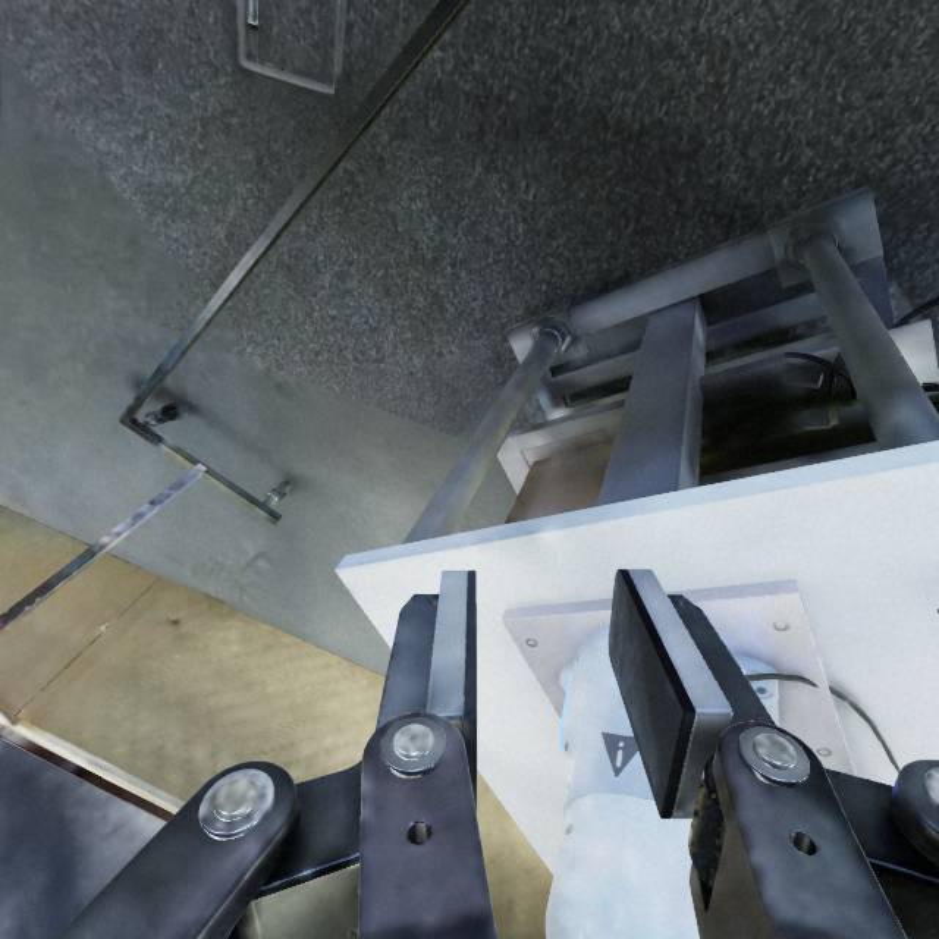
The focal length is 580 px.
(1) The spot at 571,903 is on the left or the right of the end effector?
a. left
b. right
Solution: b. right
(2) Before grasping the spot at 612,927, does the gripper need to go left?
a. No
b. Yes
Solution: a. No
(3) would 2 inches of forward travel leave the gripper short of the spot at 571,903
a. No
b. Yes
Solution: b. Yes
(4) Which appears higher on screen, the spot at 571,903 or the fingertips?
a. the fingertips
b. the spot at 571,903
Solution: a. the fingertips
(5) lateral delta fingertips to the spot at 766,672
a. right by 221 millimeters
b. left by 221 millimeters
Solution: a. right by 221 millimeters
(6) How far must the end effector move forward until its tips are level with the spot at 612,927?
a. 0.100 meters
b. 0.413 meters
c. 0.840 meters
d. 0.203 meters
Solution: a. 0.100 meters
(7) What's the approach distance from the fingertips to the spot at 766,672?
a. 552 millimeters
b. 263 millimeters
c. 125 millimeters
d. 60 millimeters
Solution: b. 263 millimeters
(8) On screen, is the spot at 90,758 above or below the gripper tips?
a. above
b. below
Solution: b. below
